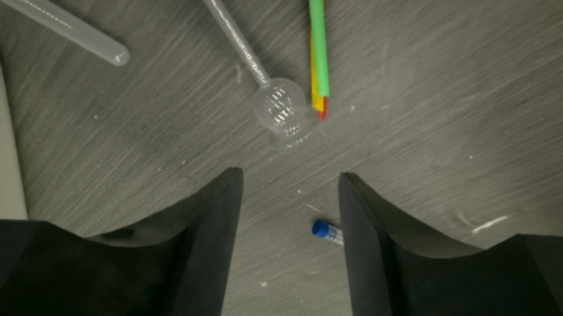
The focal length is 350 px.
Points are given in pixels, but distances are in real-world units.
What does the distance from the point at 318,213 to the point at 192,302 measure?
214 millimetres

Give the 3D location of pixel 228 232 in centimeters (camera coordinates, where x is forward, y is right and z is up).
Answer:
(12.7, -2.0, -2.8)

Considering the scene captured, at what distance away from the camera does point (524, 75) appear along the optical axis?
19.4cm

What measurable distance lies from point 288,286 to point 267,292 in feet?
0.10

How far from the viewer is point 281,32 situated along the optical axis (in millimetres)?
180

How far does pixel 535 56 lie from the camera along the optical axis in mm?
186

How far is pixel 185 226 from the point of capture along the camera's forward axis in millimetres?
86

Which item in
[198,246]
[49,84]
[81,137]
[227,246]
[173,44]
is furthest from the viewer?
[81,137]

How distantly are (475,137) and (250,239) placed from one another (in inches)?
8.13

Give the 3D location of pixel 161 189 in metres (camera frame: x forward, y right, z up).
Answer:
(0.277, -0.097, -0.026)

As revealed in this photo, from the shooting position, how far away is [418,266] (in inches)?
2.48

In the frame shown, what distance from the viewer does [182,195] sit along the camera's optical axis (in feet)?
0.92

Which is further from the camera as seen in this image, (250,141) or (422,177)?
(422,177)

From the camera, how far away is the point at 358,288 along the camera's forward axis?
111 millimetres

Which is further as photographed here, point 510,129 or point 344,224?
point 510,129

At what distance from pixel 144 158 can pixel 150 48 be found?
0.09m

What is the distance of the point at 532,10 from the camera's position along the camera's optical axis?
0.553 feet
